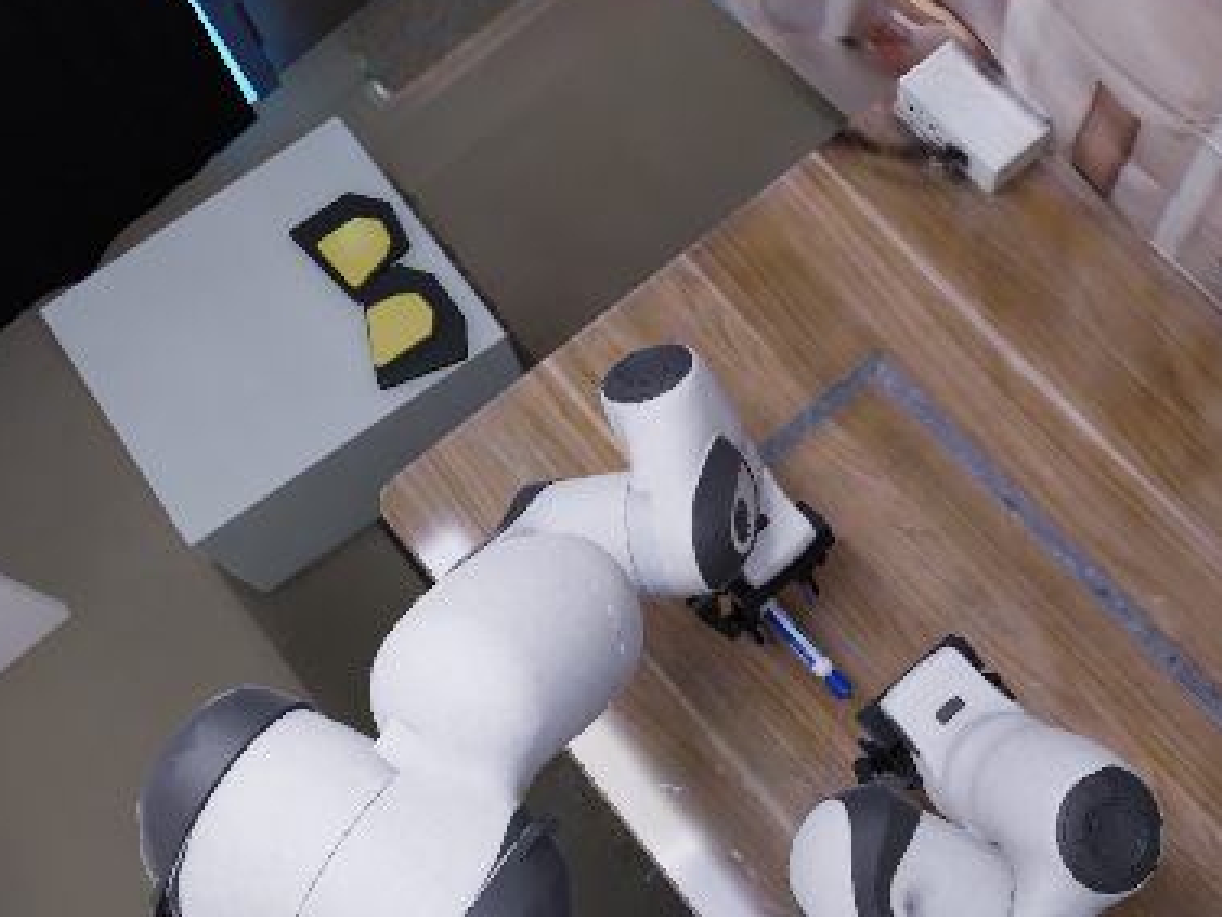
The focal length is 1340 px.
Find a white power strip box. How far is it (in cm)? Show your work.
Location: (989, 125)
Opposite edges: (917, 65), (1023, 165)
Apparent size = √((1023 - 917)² + (165 - 65)²) = 146 px
True size ≈ 14.5 cm
Depth = focal length × true size / apparent size = 1340 × 14.5 / 146 = 133.1 cm
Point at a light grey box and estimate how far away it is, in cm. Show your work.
Location: (342, 317)
Opposite edges: (136, 462), (445, 256)
Apparent size = √((445 - 136)² + (462 - 256)²) = 371 px
True size ≈ 55.3 cm
Depth = focal length × true size / apparent size = 1340 × 55.3 / 371 = 199.7 cm
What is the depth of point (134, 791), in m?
2.180
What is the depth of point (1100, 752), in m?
0.783
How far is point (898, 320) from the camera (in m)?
1.304
